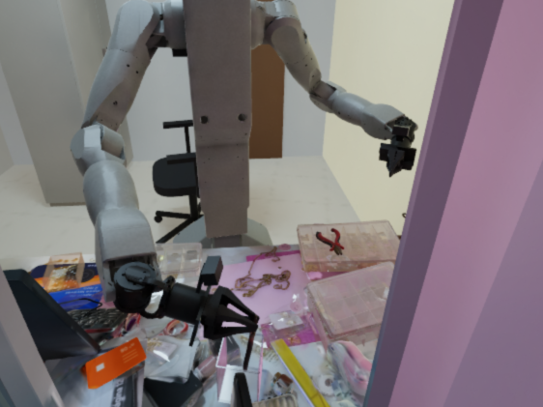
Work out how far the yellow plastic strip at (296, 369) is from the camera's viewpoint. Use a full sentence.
The camera is separated from the yellow plastic strip at (296, 369) by 73.1 cm.

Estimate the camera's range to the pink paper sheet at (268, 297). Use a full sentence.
The pink paper sheet at (268, 297) lies at roughly 90.0 cm from the camera.

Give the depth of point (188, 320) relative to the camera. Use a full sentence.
The distance between the camera and point (188, 320) comes out to 58.1 cm.

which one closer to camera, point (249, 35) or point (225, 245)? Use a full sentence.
Comparing how far point (249, 35) and point (225, 245) are from the camera, the nearer is point (249, 35).

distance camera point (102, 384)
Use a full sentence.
Point (102, 384) is at a depth of 54.4 cm.

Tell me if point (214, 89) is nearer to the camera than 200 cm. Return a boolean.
True

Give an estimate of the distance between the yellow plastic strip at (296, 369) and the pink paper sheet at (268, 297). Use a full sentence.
Taking depth into account, the yellow plastic strip at (296, 369) and the pink paper sheet at (268, 297) are 20.4 cm apart.

